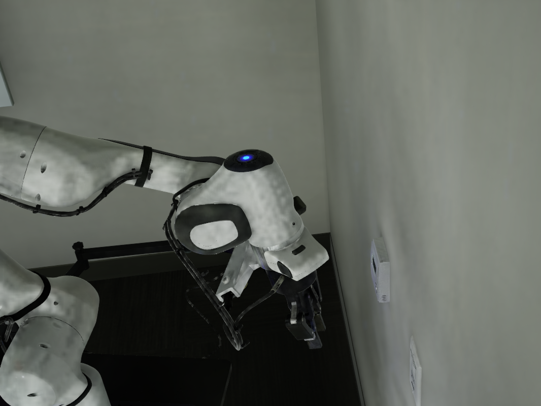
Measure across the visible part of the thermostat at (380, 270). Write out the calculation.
Physical span: about 13.8 cm
Endpoints: (380, 237), (380, 302)
Span in the image = 302 - 237 = 65 px
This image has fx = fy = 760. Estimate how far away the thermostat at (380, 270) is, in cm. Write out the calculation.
Depth = focal length * physical span / span in the image = 760 * 13.8 / 65 = 161.4 cm
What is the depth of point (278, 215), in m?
1.109
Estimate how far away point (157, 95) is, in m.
2.748
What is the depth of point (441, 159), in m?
0.967
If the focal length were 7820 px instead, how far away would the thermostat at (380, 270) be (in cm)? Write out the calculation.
Depth = focal length * physical span / span in the image = 7820 * 13.8 / 65 = 1660.2 cm
